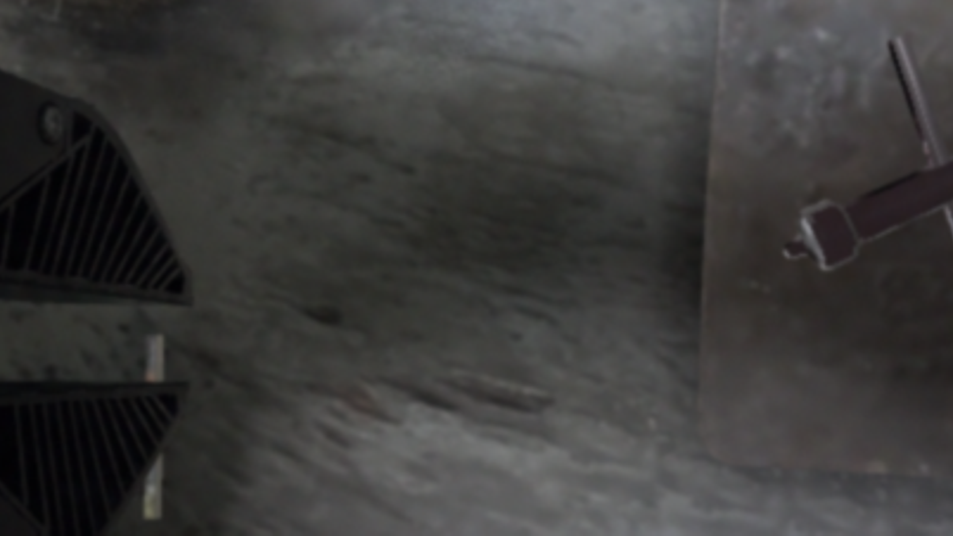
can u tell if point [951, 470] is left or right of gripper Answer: right
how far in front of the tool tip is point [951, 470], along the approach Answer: 27 millimeters
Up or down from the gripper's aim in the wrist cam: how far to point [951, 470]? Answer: down by 14 millimeters
